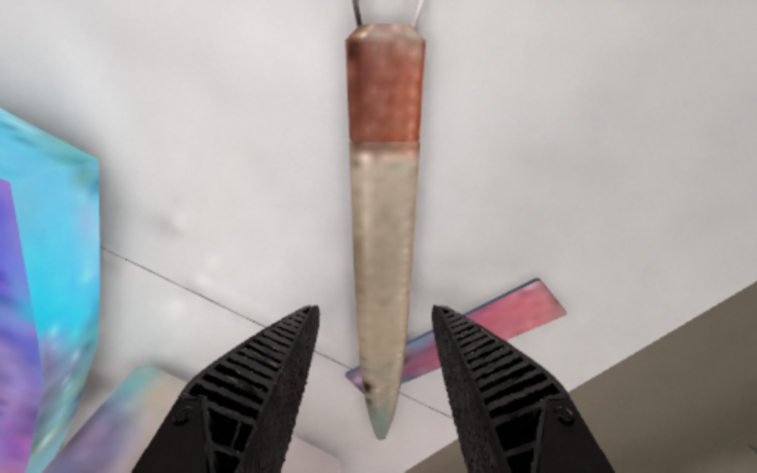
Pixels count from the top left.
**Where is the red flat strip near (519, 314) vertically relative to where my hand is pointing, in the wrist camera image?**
Down: 2.1 cm.

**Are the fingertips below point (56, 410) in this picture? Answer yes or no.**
No.

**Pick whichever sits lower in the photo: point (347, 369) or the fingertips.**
Point (347, 369).

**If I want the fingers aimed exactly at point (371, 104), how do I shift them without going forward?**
Left: 0.1 cm; up: 8.3 cm.

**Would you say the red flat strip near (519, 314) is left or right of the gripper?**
Right.

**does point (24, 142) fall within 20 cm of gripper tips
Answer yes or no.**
Yes.

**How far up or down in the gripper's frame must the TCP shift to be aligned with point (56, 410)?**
Down: 9.0 cm.

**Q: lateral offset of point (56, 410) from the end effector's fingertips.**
Left: 20.1 cm.

